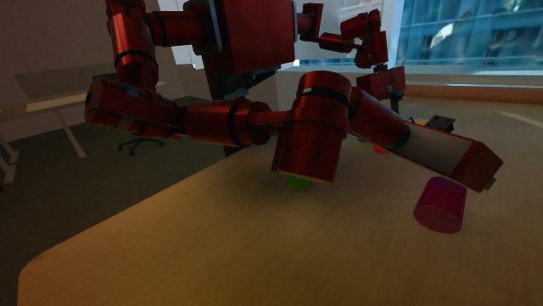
| distant one of the point at (369, 37), the purple plastic cup at pixel (444, 207) | The point at (369, 37). |
| distant one of the point at (222, 0), the point at (134, 24) | The point at (222, 0). |
| distant one of the point at (221, 25), the point at (162, 14) | The point at (221, 25). |
| distant one of the point at (262, 59), the point at (431, 148) | The point at (262, 59). |
| estimated 3D distance, the purple plastic cup at pixel (444, 207) to the point at (222, 0) | 27 in. |
